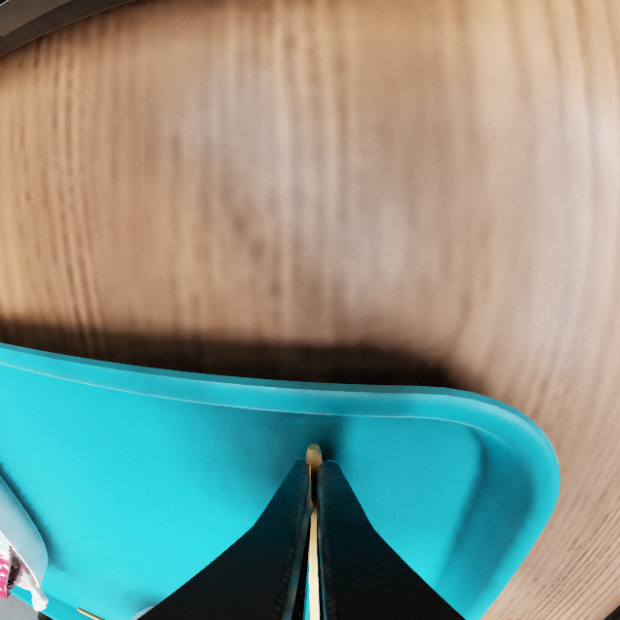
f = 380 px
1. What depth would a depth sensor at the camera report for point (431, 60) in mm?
Roughly 61 mm
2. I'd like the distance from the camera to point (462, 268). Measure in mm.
Roughly 76 mm
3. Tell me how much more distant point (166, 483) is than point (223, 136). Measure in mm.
Roughly 37 mm
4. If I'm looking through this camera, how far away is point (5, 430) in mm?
Roughly 121 mm
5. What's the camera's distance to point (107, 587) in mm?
Roughly 166 mm
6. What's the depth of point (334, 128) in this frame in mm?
Roughly 69 mm
